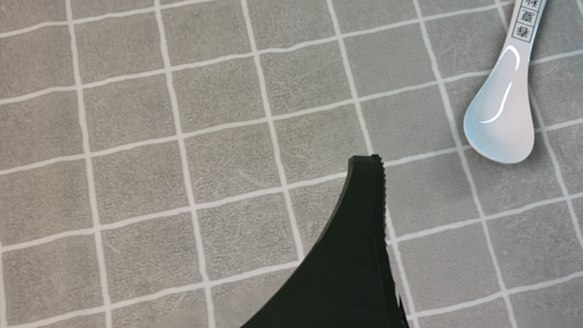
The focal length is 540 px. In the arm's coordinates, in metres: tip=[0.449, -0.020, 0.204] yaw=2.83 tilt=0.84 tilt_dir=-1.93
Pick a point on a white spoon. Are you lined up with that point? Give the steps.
White spoon: at (490, 111)
Where the gripper would land if lowered straight down: (404, 254)
Offset right in the picture ≈ 0.049 m
Offset up in the picture ≈ 0.076 m
Picture right, in the arm's axes = (cos(yaw), sin(yaw)) = (cos(2.83), sin(2.83)) = (-0.952, 0.307)
Picture up, in the arm's axes = (-sin(yaw), cos(yaw)) = (-0.307, -0.952)
Move = offset right × picture right + offset up × picture up = 0.049 × (-0.952, 0.307) + 0.076 × (-0.307, -0.952) = (-0.070, -0.057) m
Target = tip + move = (0.449, -0.020) + (-0.070, -0.057) = (0.379, -0.077) m
Length of the move = √((-0.070)² + (-0.057)²) = 0.090 m
Lined up (within 0.02 m)? 0.090 ≥ 0.02, so no
